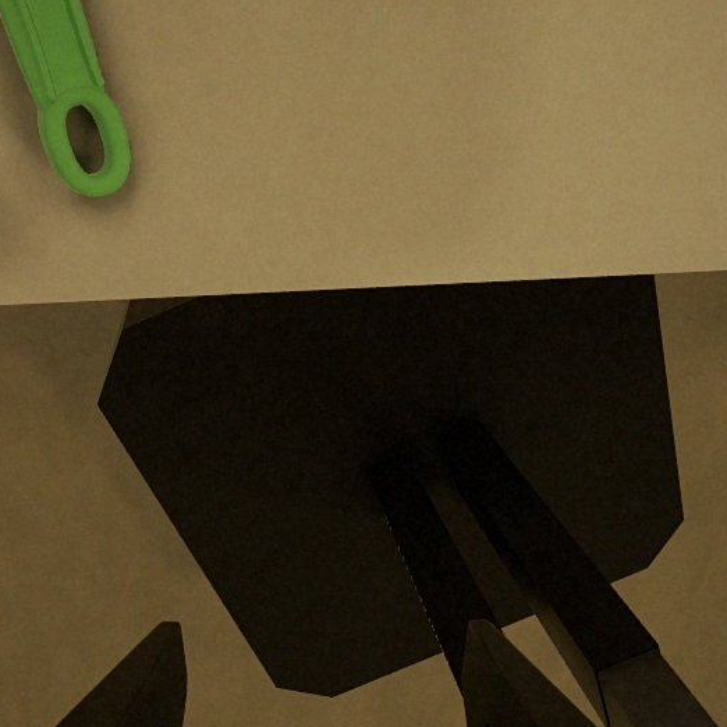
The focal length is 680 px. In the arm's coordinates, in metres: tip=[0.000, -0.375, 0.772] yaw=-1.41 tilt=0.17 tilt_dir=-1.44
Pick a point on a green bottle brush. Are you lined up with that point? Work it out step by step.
Green bottle brush: pixel (55, 18)
Going straight down, the gripper lands at: (209, 140)
Error right in the image ≈ -0.039 m
Error up in the image ≈ 0.090 m
Image right, in the arm's axes = (cos(yaw), sin(yaw)) = (cos(-1.41), sin(-1.41)) = (0.160, -0.987)
Image up, in the arm's axes = (-sin(yaw), cos(yaw)) = (0.987, 0.160)
Move = error right × image right + error up × image up = -0.039 × (0.160, -0.987) + 0.090 × (0.987, 0.160) = (0.083, 0.053) m
New position = tip + move = (0.000, -0.375) + (0.083, 0.053) = (0.083, -0.322) m
Distance to move = √(0.083² + 0.053²) = 0.098 m
Lined up (within 0.02 m)? 0.098 ≥ 0.02, so no
